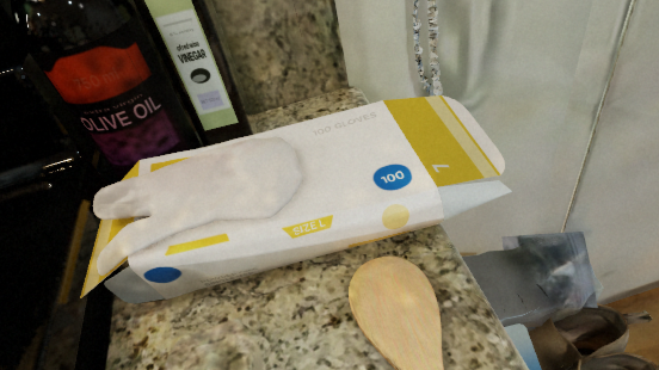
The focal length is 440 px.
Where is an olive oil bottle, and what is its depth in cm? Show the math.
Pixel: (100, 28)
Edges: (38, 66), (138, 16)
Apparent size = √((138 − 38)² + (66 − 16)²) = 112 px
True size ≈ 8.6 cm
Distance = focal length × true size ÷ apparent size = 440 × 8.6 ÷ 112 = 33.8 cm
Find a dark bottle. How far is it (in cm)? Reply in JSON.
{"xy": [177, 22], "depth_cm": 36.9}
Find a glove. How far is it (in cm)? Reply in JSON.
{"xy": [211, 173], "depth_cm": 34.1}
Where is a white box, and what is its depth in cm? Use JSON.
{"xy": [338, 154], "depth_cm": 36.8}
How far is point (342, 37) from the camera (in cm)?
50.6
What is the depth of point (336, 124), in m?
0.40
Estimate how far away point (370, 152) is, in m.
0.36
